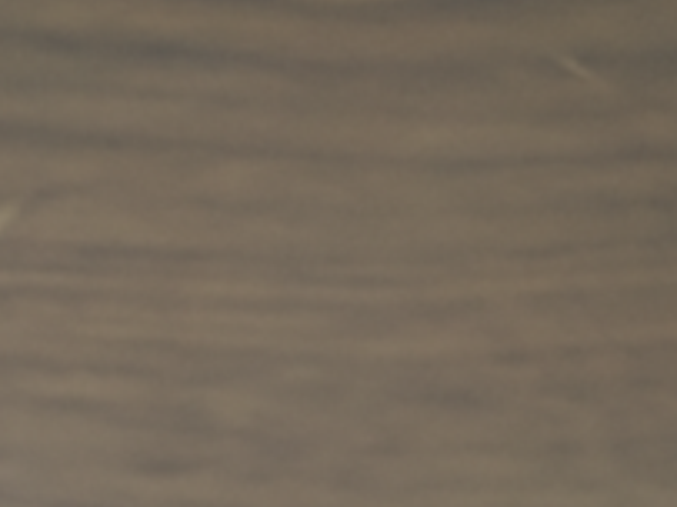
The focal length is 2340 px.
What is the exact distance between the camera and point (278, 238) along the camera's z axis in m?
0.219

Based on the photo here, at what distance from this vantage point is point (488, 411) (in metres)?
0.209

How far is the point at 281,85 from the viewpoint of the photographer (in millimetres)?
231

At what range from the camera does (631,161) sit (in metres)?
0.228

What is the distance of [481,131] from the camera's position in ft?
0.751

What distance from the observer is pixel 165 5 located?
0.776 ft

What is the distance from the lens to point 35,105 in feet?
0.746
